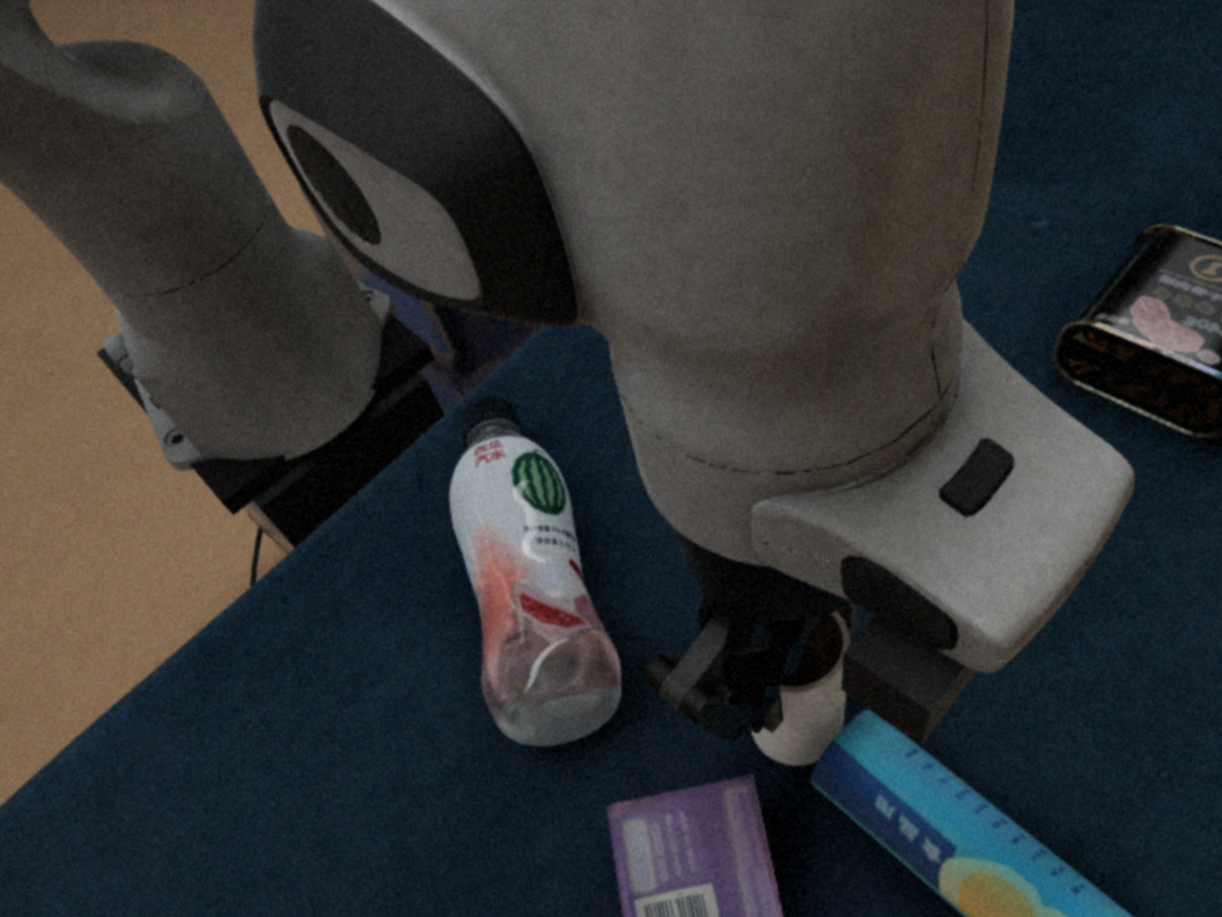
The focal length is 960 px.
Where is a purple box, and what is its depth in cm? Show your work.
Position in the image: (664, 853)
Edges: (619, 897), (771, 867)
Span in the image = sqrt((771 - 619)^2 + (897 - 867)^2) = 155 px
True span ≈ 6.6 cm
Depth = focal length * true span / span in the image = 960 * 6.6 / 155 = 40.9 cm
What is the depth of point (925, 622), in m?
0.229
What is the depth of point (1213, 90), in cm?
67.6
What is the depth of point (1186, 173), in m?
0.637
